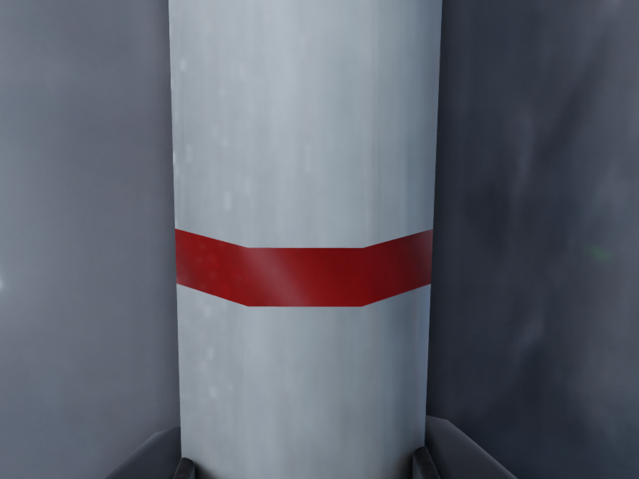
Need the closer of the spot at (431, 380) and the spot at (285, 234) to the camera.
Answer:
The spot at (285, 234).
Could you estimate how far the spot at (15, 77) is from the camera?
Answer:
3.8 inches.
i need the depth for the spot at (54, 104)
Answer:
3.8 inches.
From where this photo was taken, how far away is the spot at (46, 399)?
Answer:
4.1 inches.
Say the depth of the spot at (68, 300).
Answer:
4.0 inches.
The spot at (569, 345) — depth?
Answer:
4.1 inches.
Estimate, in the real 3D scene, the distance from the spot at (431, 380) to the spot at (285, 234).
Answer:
1.7 inches.
